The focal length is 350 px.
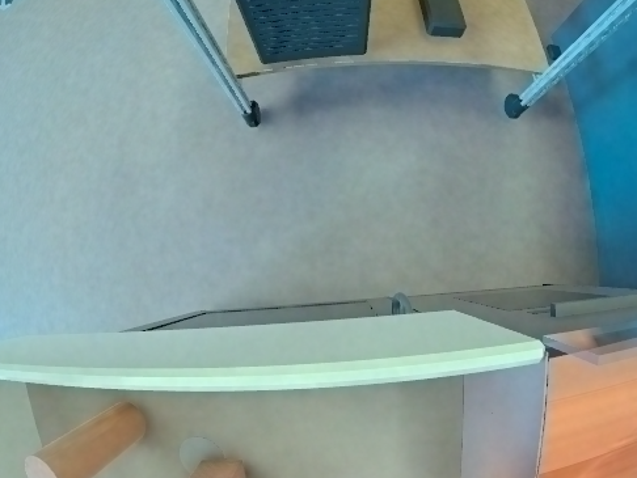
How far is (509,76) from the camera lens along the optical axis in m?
0.653

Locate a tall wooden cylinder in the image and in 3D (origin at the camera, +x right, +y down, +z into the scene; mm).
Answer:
[122, 426], at (-123, 108, 171)

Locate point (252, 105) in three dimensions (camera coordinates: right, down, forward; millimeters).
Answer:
(-120, -243, 606)

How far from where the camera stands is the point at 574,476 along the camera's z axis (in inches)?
3.48

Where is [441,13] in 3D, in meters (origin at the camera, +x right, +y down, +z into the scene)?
(0.181, -0.362, 0.458)

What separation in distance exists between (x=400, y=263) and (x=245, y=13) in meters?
0.480

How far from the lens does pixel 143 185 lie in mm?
688

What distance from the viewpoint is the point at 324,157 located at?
0.662 meters

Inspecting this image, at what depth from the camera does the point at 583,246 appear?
0.605m

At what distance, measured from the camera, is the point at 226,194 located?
670 mm

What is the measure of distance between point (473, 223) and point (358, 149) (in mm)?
259

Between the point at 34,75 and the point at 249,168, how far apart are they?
835 mm

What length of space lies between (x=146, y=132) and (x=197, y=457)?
2.306 feet

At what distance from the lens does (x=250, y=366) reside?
0.106 meters

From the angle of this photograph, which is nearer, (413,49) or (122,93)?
(413,49)

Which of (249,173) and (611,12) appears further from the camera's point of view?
(249,173)

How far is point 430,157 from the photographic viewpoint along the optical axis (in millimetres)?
647
